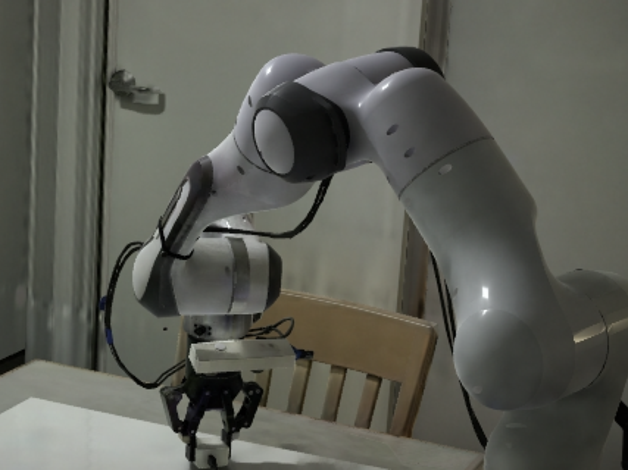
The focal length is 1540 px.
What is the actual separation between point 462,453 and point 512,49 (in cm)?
159.1

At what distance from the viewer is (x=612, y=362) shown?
144.8 cm

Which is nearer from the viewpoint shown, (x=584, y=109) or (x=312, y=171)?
(x=312, y=171)

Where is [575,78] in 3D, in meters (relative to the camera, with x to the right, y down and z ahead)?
(0.600, -0.359, 3.539)

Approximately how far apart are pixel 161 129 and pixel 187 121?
0.079 m

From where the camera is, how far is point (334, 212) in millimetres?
3736

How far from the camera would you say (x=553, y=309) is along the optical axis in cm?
138.4

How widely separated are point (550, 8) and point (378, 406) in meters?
1.048

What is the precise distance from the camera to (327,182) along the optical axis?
175.8 cm

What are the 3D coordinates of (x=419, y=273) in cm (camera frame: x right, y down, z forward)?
(25.9, 9.5, 377.0)

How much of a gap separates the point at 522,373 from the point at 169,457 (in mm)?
848

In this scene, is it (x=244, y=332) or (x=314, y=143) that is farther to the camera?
(x=244, y=332)

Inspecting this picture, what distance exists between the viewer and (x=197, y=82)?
381.0 centimetres

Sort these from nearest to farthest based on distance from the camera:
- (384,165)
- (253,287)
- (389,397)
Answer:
(384,165) → (253,287) → (389,397)

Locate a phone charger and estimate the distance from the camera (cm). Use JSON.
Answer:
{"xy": [208, 444], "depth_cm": 206.2}

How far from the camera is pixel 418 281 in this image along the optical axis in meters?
3.775

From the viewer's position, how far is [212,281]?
6.143 feet

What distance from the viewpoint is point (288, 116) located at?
5.002ft
